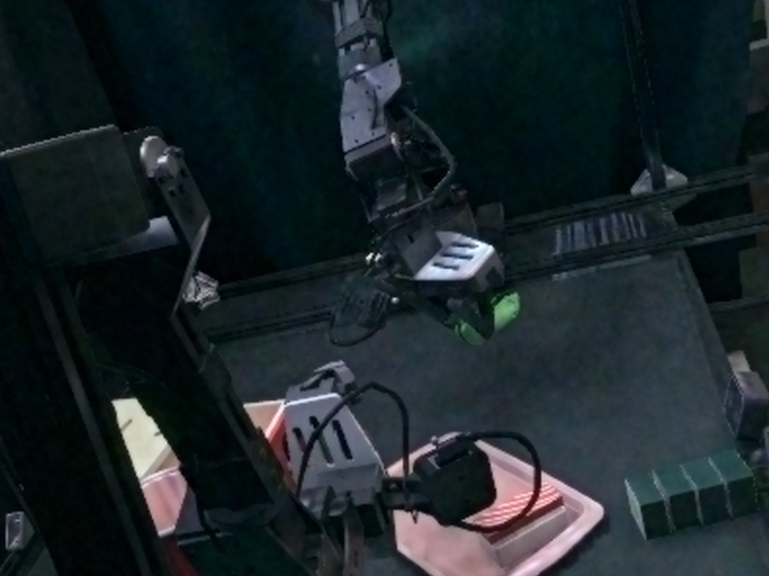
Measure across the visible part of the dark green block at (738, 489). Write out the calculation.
Actual size ≈ 5.1 cm
Endpoints: (724, 451), (748, 513)
Size in pixels = √((748 − 724)² + (513 − 451)²) = 66 px
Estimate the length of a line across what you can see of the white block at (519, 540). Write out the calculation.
Actual size ≈ 7.5 cm
Endpoints: (484, 552), (570, 524)
Size in pixels = √((570 − 484)² + (552 − 524)²) = 90 px
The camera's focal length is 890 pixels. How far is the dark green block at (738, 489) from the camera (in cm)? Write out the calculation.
Depth = focal length × actual size / size in pixels = 890 × 5.1 / 66 = 68.8 cm
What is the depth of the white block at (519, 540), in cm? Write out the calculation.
Depth = focal length × actual size / size in pixels = 890 × 7.5 / 90 = 74.2 cm
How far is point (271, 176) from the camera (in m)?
1.400
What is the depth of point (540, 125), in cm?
131.8
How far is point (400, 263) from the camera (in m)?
0.840
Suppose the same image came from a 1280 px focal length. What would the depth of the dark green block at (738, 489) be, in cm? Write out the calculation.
Depth = focal length × actual size / size in pixels = 1280 × 5.1 / 66 = 98.9 cm
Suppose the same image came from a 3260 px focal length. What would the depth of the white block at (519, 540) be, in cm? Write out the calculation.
Depth = focal length × actual size / size in pixels = 3260 × 7.5 / 90 = 271.7 cm
